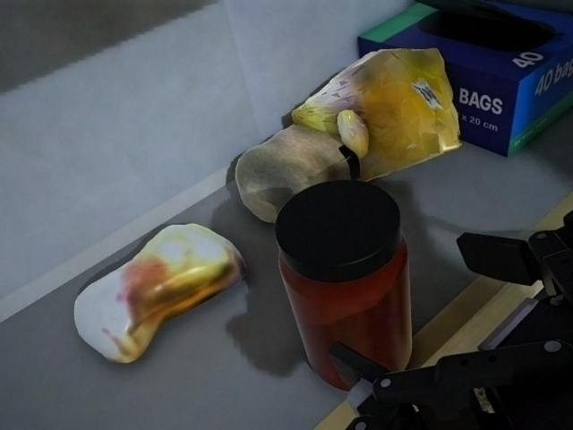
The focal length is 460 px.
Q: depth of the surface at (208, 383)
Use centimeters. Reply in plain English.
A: Roughly 31.9 cm from the viewpoint.
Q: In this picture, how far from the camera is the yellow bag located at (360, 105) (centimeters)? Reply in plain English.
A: 40.1 cm.
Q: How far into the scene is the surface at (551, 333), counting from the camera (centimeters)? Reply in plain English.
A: Close to 15.7 cm.
